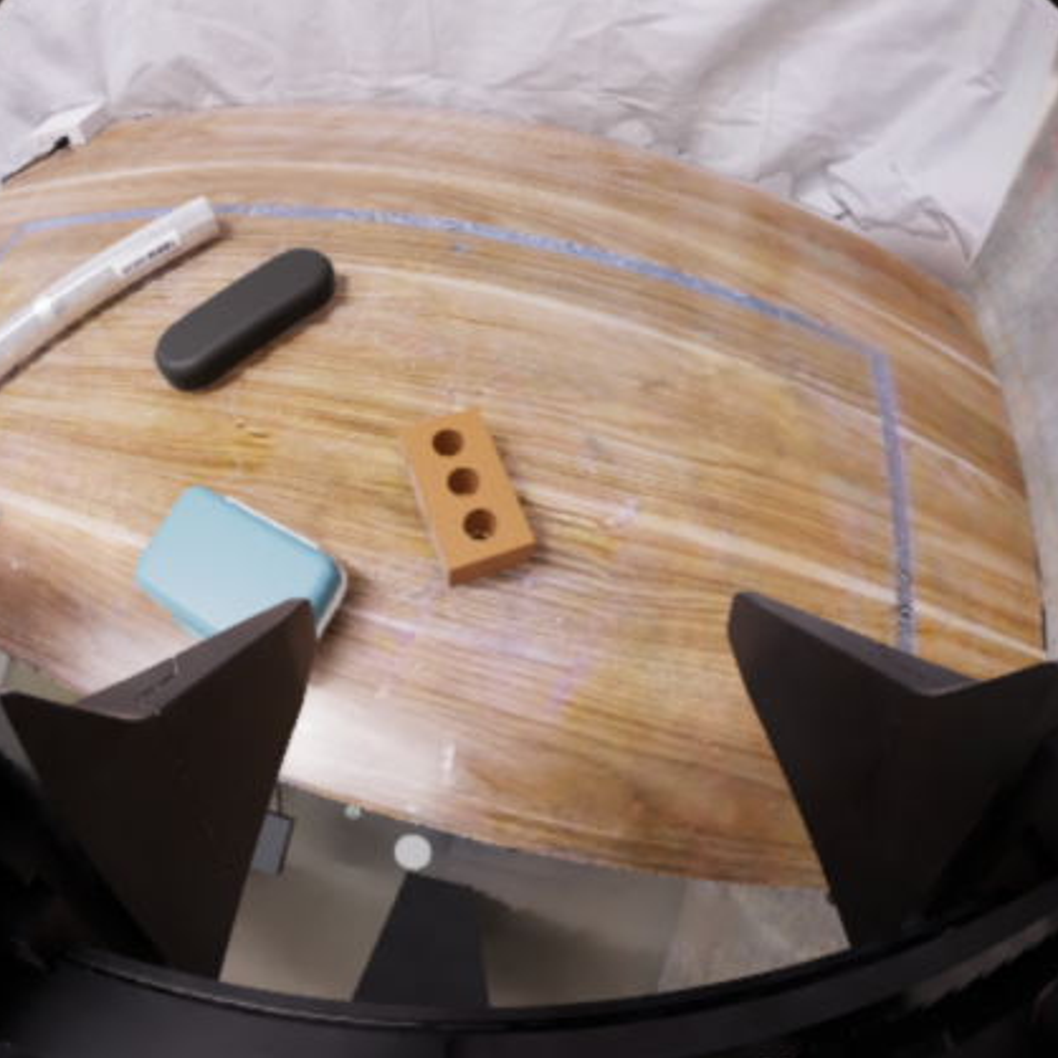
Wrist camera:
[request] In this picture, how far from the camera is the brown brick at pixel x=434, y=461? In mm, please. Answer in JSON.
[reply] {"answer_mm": 328}
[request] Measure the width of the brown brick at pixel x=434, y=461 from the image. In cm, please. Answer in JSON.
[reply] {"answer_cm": 5.5}
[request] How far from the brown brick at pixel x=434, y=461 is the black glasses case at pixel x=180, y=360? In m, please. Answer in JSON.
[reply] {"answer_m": 0.212}
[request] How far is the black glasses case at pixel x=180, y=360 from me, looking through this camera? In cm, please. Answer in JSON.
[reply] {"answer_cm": 34.4}
